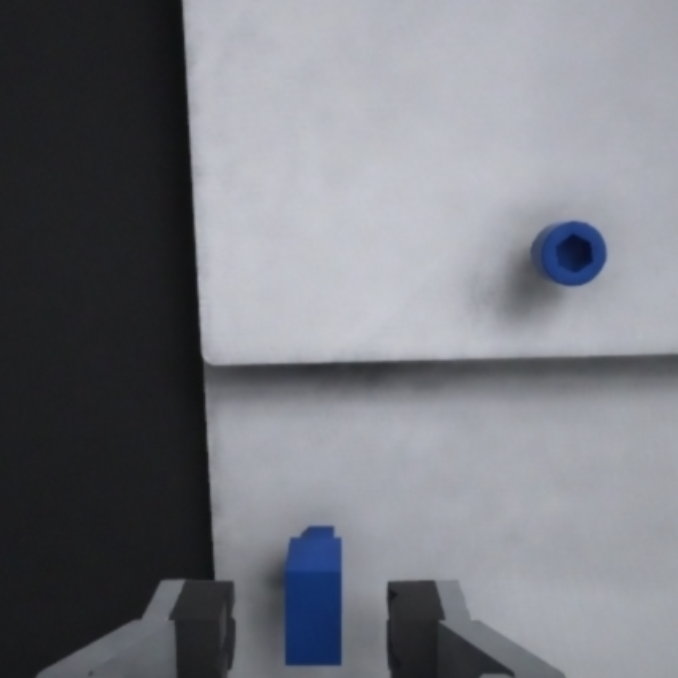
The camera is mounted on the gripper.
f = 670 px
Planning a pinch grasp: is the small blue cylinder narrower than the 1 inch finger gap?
yes
